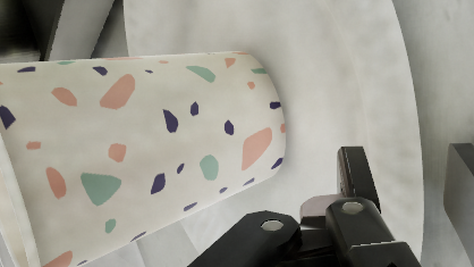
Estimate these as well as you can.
### Give the horizontal offset in the image from the fingertips to the speckled paper cup @ <62, 125>. A rough figure will do. Spell it out.
Left by eleven centimetres

### The surface at <120, 83> is on the left or the right of the end effector?
Left

### Robot, how far forward along the gripper's axis is the surface at <120, 83> from your fingertips? A rough figure will do. Spell it out.
Five centimetres

### What's the z-distance of the speckled paper cup @ <62, 125> from the camera? A rough figure will do. Spell it out.
Nineteen centimetres

